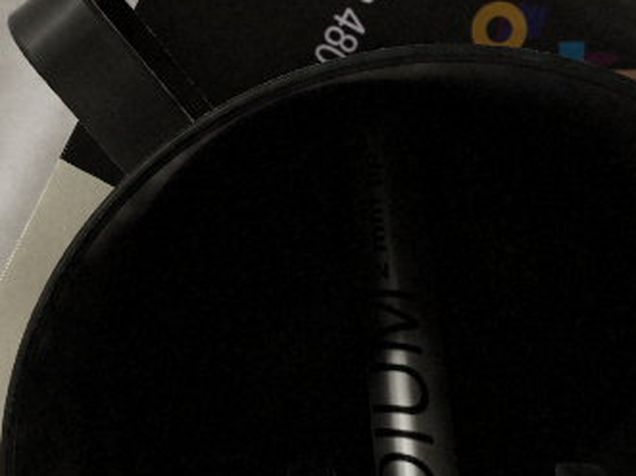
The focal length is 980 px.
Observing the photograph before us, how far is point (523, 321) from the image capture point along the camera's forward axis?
0.228 m

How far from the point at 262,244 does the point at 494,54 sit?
3.92 inches

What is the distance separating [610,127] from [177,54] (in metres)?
0.096

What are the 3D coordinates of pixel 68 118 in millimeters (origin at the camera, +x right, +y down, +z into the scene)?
(-63, -30, 246)

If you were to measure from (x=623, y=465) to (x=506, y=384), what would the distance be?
0.103 ft

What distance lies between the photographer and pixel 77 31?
0.134 metres

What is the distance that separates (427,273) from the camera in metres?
0.187

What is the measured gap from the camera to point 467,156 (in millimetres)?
220

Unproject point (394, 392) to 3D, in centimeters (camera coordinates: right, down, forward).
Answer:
(1.3, 2.7, 17.3)

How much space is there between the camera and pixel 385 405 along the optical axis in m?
0.173

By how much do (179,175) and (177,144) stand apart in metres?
0.075

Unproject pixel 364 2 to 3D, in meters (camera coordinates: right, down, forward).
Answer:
(0.010, -0.052, 0.216)

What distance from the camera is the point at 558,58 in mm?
133

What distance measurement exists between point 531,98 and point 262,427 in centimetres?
10.0

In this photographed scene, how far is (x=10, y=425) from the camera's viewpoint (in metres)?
0.138

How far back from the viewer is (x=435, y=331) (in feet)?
0.594

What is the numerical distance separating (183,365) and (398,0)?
9.5cm

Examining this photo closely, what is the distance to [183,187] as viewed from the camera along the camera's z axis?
8.31 inches
